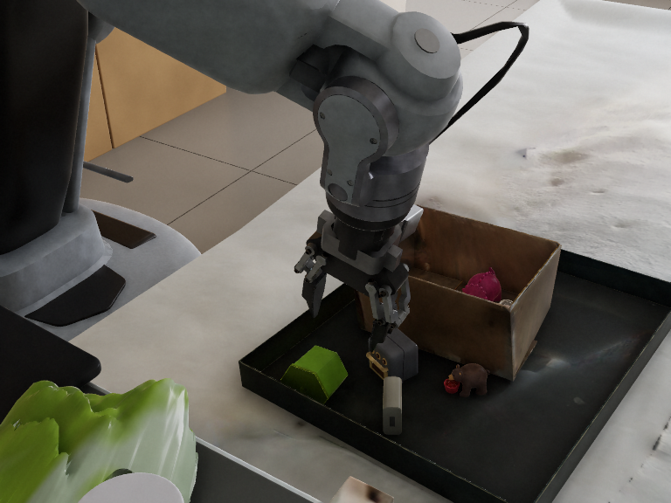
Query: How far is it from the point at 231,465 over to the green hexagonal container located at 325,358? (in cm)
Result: Approximately 34.6 cm.
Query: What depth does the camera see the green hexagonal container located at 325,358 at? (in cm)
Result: Roughly 77.6 cm from the viewpoint.
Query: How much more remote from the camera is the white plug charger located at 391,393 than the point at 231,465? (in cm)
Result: About 31.0 cm.
